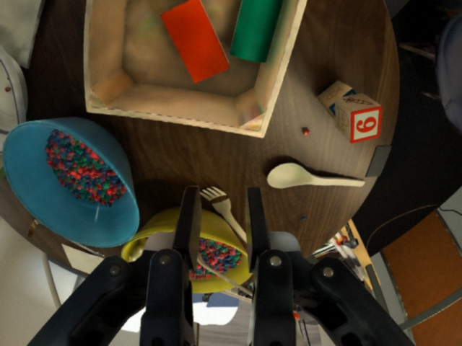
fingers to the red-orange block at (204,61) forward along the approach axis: 8.1 centimetres
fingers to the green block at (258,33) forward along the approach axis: 8.1 centimetres
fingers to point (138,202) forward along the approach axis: 11.5 centimetres
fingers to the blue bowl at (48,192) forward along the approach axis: 7.6 centimetres
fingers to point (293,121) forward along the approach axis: 11.8 centimetres
